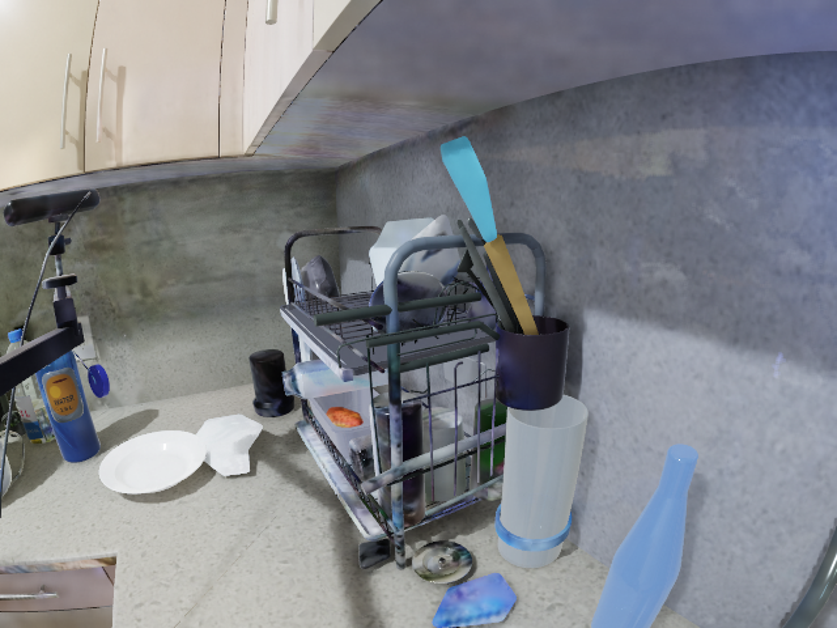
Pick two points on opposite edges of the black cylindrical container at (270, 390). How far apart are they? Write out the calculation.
Physical size ≈ 15.9 cm
Edges: (268, 349), (274, 417)
Size in the image = √((274 - 268)² + (417 - 349)²) = 68 px
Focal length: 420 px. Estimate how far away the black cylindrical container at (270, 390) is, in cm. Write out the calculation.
Distance from the camera = focal length × physical size / size in the image = 420 × 15.9 / 68 = 98.2 cm
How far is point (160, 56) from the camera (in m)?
0.61
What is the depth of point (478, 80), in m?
0.40
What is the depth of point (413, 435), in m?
0.47
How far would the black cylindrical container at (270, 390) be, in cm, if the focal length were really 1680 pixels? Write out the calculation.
Distance from the camera = focal length × physical size / size in the image = 1680 × 15.9 / 68 = 392.8 cm
